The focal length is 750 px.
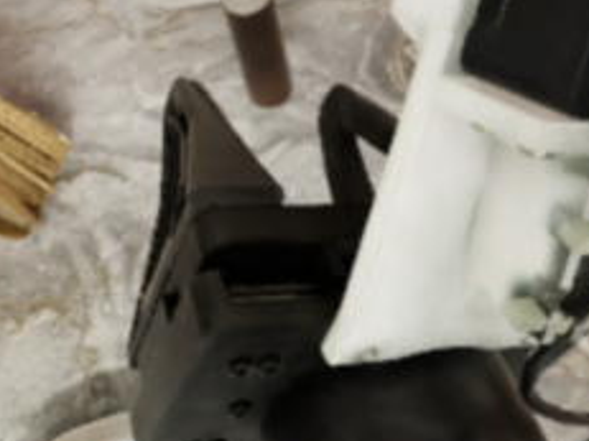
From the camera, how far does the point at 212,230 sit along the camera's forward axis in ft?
0.479

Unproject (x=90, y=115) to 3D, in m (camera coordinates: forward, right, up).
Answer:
(0.347, -0.098, 0.050)

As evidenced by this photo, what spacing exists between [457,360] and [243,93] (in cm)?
22.4

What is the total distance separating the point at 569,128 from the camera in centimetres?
10.9

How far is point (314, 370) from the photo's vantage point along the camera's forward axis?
0.154 metres

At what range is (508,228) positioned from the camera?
0.133 metres

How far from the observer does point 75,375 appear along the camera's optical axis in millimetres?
350

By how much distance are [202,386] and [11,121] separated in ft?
0.615

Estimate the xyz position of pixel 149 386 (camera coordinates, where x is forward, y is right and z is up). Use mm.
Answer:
(165, -32, -36)

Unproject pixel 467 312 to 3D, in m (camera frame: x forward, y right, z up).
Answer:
(0.147, 0.033, -0.017)

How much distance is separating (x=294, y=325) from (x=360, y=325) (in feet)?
0.040

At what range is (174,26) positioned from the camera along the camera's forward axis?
0.348 metres

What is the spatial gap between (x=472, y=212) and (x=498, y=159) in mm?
11

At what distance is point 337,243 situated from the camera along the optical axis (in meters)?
0.155

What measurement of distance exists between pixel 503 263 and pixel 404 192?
2.1 centimetres

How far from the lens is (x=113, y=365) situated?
35.1 centimetres

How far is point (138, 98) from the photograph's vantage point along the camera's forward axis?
13.71 inches

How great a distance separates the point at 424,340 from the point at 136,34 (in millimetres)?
250
